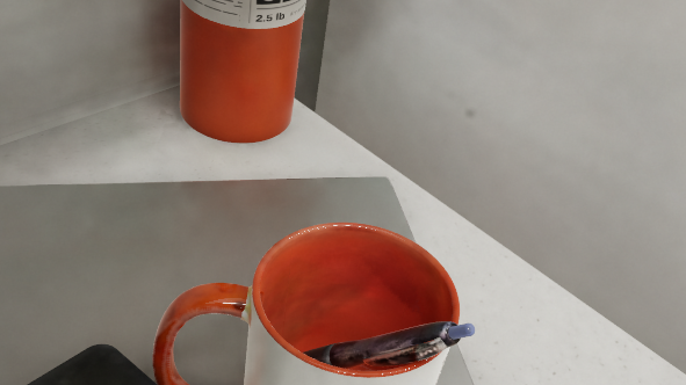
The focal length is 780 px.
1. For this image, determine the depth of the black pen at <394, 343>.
0.291m
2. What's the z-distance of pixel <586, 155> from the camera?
0.523m
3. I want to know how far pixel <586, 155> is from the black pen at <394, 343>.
0.288m
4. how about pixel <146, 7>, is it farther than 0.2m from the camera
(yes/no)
yes
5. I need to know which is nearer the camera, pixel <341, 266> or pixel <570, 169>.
pixel <341, 266>
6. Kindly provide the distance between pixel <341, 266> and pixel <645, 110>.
0.248m
